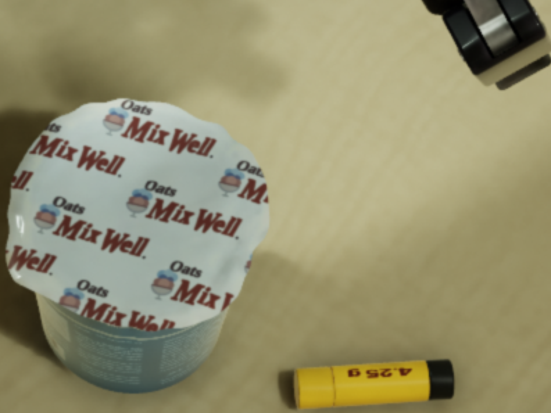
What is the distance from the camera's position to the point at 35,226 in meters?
1.133

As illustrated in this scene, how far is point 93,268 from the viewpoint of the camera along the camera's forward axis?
1.128 m

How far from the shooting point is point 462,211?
4.089 feet

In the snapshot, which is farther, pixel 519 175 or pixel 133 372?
pixel 519 175

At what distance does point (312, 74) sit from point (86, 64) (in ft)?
0.307

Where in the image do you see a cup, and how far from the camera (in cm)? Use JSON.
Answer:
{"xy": [92, 189], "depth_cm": 114.4}

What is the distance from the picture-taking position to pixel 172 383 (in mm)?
1195

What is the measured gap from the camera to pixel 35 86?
4.125ft

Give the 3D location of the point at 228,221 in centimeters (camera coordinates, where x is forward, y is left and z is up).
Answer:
(114.0, 1.8, -0.5)

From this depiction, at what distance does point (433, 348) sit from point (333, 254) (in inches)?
2.23

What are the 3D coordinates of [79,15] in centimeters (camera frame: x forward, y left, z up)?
(127.5, 8.1, 7.9)

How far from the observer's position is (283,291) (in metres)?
1.222

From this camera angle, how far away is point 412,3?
129.1 centimetres

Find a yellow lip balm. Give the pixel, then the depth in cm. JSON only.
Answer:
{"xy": [368, 377], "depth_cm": 118.9}

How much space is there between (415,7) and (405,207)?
96mm

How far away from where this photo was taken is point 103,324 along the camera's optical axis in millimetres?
1126

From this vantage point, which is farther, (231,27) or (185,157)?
(231,27)

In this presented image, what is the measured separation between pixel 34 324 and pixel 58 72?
0.116m

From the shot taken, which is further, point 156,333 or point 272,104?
point 272,104
